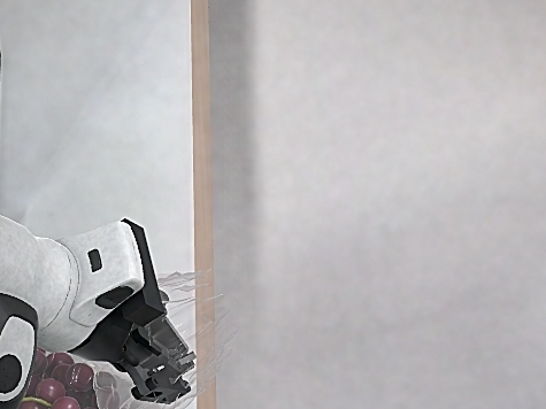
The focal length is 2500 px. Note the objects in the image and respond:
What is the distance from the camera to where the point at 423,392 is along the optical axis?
3277 mm

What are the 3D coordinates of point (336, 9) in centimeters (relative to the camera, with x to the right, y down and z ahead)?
(9.1, -28.2, 363.2)

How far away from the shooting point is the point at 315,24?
3.618m

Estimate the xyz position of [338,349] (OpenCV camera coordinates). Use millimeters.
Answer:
(87, 193, 3316)

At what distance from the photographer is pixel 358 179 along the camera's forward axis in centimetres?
346.6

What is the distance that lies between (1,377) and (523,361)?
54.83 inches

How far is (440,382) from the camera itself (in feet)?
10.778

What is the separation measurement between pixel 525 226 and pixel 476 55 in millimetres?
297

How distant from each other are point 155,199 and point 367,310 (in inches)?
35.54

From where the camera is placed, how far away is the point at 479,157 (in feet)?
11.422

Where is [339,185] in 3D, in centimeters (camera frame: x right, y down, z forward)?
(9.2, -2.6, 346.2)

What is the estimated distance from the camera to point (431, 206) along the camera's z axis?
3.439 metres

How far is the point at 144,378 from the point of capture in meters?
2.180

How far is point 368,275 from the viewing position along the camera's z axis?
11.088 ft

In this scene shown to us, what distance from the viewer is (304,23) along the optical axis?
11.876 ft

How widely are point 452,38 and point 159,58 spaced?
1.079m
